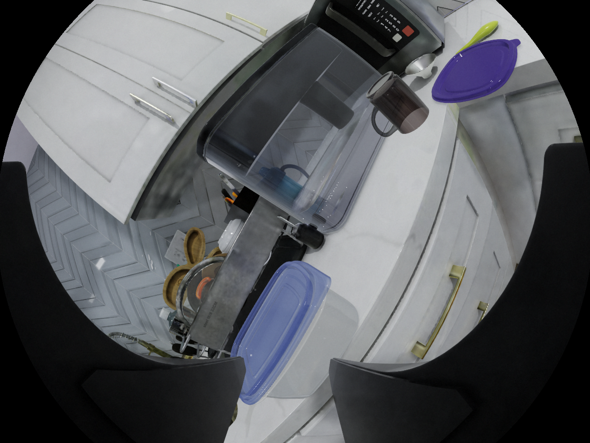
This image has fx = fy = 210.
### What distance separates the purple lid at 466,74 from the camera? Tell me briefly.
The depth is 18.7 cm.

### distance camera the steel funnel at 425,66
Tell me briefly.
Approximately 30.0 cm.

### What is the distance between the camera and the clear water dispenser at 325,118? Tell me briefly.
I'd estimate 30.5 cm.

